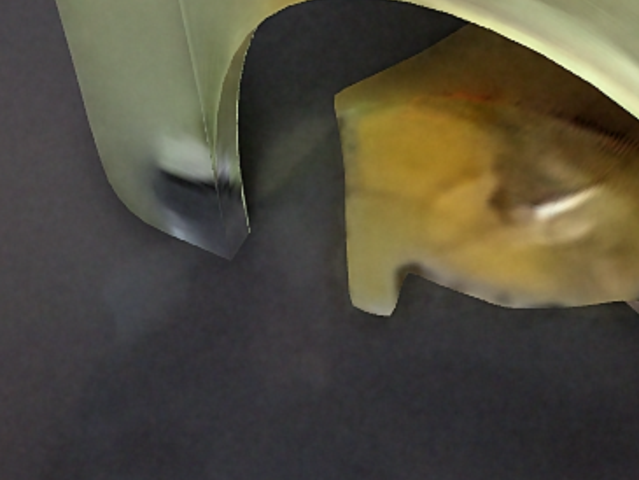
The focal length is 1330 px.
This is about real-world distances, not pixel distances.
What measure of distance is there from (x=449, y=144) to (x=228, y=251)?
0.245 feet

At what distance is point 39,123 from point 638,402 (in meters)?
0.219

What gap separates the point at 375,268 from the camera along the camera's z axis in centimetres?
39.3

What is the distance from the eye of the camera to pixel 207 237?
0.408 meters

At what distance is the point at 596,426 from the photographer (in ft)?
1.192

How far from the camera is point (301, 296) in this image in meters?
0.400

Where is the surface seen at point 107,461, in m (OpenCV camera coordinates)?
(-0.061, 0.063, 0.384)

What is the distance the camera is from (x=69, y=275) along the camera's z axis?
419mm

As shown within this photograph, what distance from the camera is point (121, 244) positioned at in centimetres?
42.1

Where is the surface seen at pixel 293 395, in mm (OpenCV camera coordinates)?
(-8, 44, 384)

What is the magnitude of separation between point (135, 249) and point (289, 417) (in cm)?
7.9

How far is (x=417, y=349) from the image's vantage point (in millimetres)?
384

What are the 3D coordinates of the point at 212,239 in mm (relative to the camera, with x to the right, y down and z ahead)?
(-33, 0, 407)

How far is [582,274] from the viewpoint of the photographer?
1.257 feet

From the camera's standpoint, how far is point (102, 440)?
0.387m

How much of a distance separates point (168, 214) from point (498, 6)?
0.534ft
